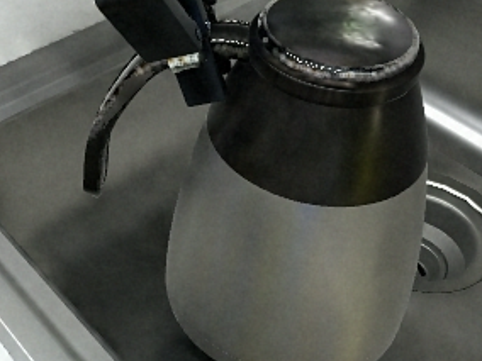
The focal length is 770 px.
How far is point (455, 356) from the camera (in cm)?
50.6
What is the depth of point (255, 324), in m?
0.42
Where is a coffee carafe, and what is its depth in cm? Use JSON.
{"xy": [297, 260], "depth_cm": 38.7}
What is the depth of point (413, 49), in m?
0.36
